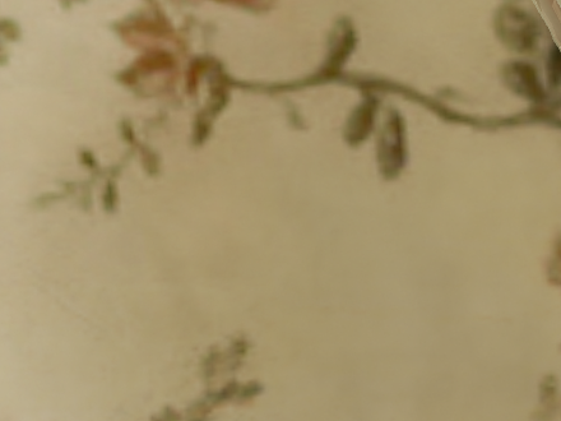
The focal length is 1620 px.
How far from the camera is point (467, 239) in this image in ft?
0.94

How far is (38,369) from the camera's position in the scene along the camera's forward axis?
298 mm

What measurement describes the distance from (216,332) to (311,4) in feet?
0.20

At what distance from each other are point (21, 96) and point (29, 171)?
1.4cm

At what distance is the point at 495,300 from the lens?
0.28 m

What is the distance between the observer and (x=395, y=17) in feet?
0.95

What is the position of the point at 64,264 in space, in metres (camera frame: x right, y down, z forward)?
(-0.039, 0.010, 0.298)

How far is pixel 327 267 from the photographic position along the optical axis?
29.0 centimetres

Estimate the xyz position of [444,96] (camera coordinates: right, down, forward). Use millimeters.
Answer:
(29, -20, 289)

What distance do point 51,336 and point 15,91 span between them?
0.146 ft

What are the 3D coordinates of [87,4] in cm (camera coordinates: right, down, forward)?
(-3.4, -3.7, 29.7)

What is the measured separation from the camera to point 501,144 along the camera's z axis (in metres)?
0.29

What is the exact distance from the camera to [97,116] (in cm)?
29.6

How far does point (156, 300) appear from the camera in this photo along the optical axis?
0.29 meters

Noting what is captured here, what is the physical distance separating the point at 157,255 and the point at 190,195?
12 millimetres

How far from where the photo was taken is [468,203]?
287 millimetres
